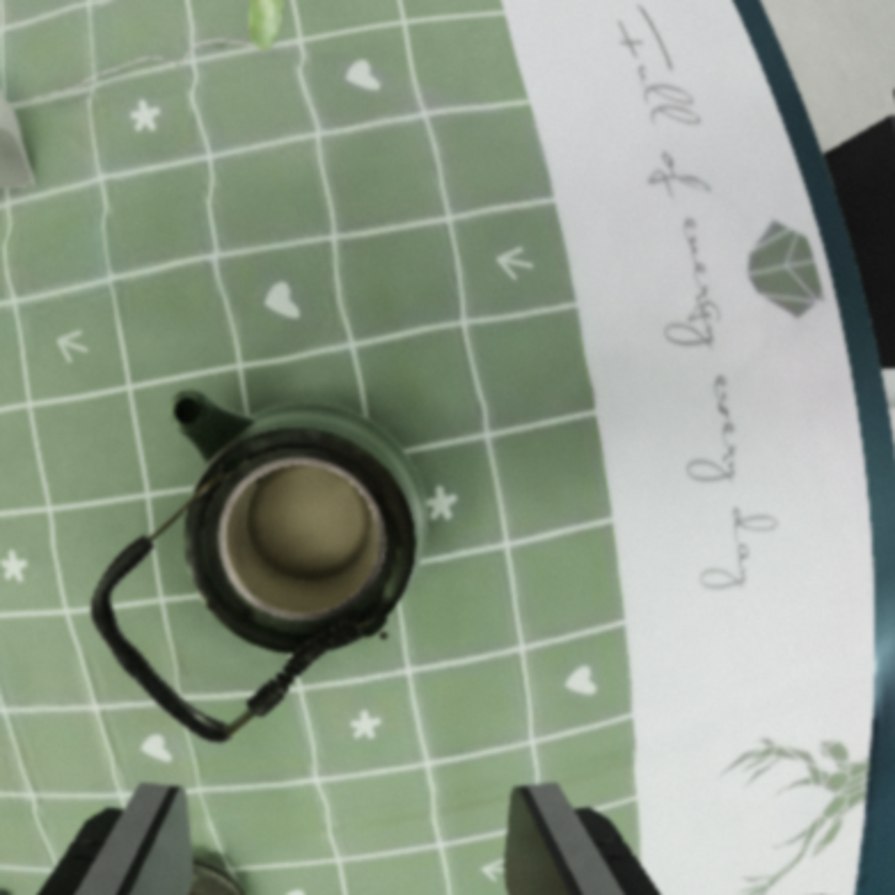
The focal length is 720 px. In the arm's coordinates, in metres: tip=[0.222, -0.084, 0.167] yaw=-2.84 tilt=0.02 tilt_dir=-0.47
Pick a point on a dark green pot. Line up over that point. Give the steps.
Dark green pot: at (381, 461)
Spot straight below the gripper: (352, 624)
Offset right in the picture ≈ 0.010 m
Offset up in the picture ≈ 0.055 m
Picture right, in the arm's axes = (cos(yaw), sin(yaw)) = (cos(-2.84), sin(-2.84)) = (-0.955, -0.297)
Picture up, in the arm's axes = (-sin(yaw), cos(yaw)) = (0.297, -0.955)
Move = offset right × picture right + offset up × picture up = 0.010 × (-0.955, -0.297) + 0.055 × (0.297, -0.955) = (0.007, -0.055) m
Target = tip + move = (0.222, -0.084) + (0.007, -0.055) = (0.229, -0.139) m
Length of the move = √(0.007² + (-0.055)²) = 0.055 m
Lined up before the move (within 0.02 m)? 0.055 ≥ 0.02, so no
